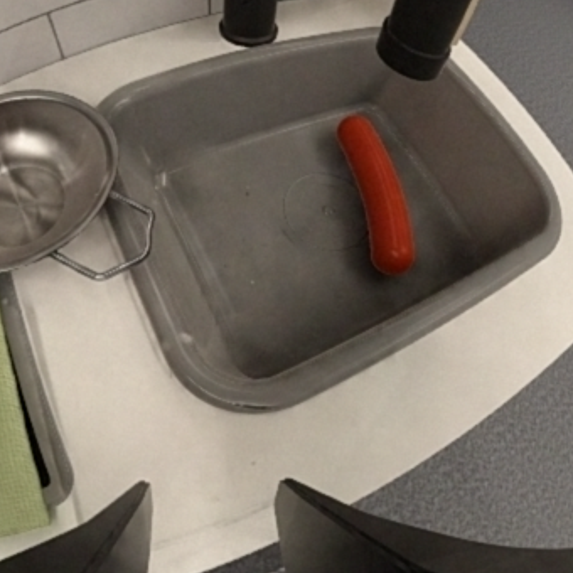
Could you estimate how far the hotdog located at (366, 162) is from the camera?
0.264 metres

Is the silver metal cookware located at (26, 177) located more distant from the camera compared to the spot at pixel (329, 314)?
No

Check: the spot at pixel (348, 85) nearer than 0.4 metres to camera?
Yes

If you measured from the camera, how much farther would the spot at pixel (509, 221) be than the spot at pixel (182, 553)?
0.119 metres

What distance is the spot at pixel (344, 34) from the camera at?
0.245 metres

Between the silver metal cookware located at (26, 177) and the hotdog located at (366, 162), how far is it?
0.197 metres

